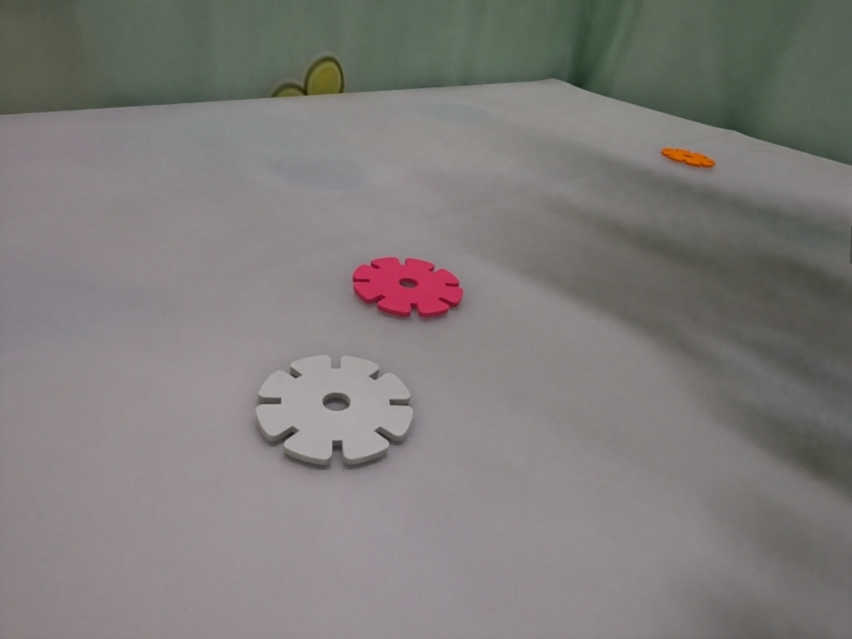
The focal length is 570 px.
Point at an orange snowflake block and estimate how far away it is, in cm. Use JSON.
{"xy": [677, 156], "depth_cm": 35.2}
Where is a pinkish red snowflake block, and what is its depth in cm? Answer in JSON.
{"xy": [398, 299], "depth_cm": 15.8}
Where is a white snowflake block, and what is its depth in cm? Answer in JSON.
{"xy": [306, 398], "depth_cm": 11.9}
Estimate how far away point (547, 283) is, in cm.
18.6
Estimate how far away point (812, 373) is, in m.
0.162
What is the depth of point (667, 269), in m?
0.209
